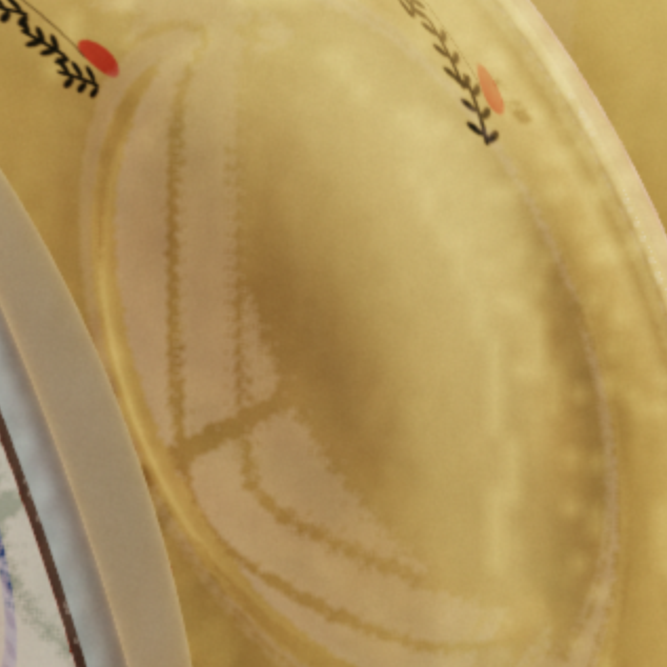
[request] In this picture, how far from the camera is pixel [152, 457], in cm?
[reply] The camera is 20.5 cm from pixel [152, 457].
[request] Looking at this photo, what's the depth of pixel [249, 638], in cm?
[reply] I'd say 19.9 cm.
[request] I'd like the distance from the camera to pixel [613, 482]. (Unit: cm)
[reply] The depth is 13.5 cm.
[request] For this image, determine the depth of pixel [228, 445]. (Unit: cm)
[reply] About 18.5 cm from the camera.
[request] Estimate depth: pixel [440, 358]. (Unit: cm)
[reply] It's about 14.7 cm away.
